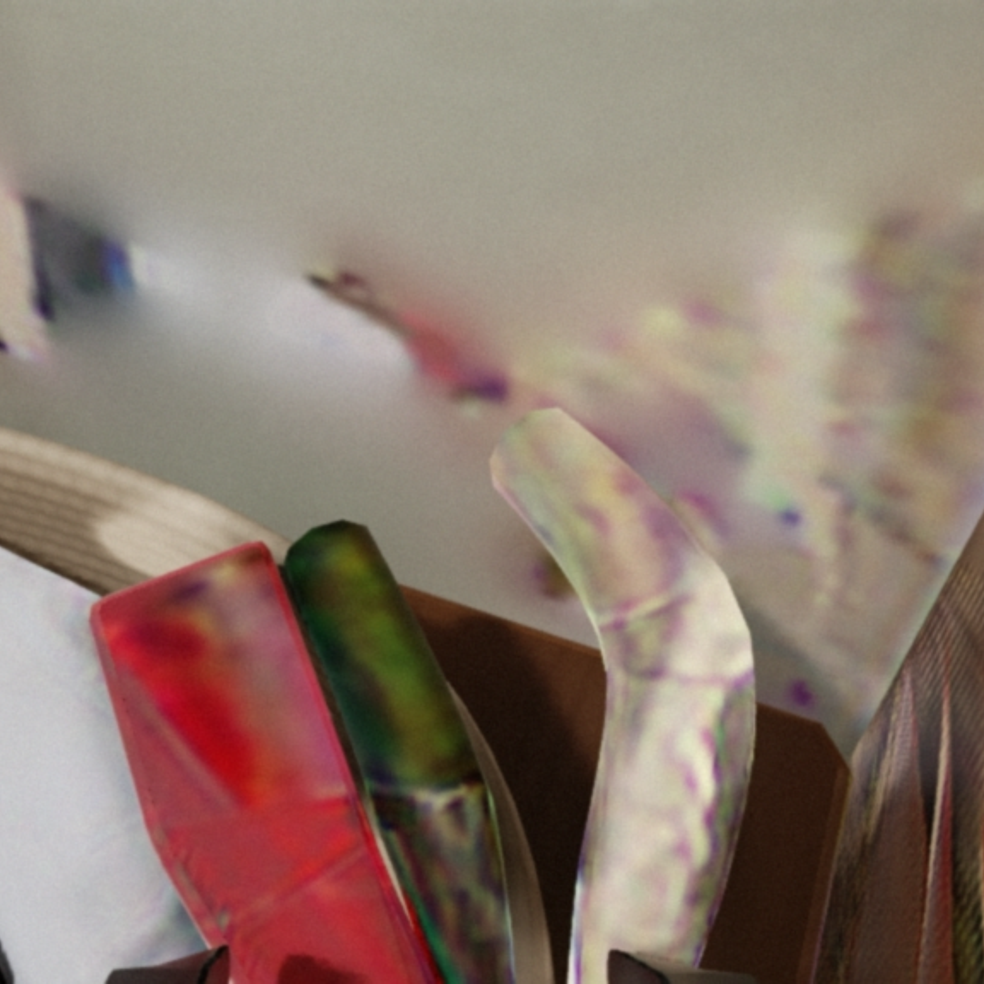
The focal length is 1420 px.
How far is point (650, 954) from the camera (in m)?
0.23
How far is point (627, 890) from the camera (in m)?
0.23
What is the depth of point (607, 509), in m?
0.29
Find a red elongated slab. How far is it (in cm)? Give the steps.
Location: (282, 793)
Opposite edges: (145, 828), (470, 738)
Size in pixels = sqrt((470 - 145)**2 + (828 - 738)**2) = 337 px
Physical size ~ 6.3 cm
Depth = focal length * physical size / size in pixels = 1420 * 6.3 / 337 = 26.5 cm
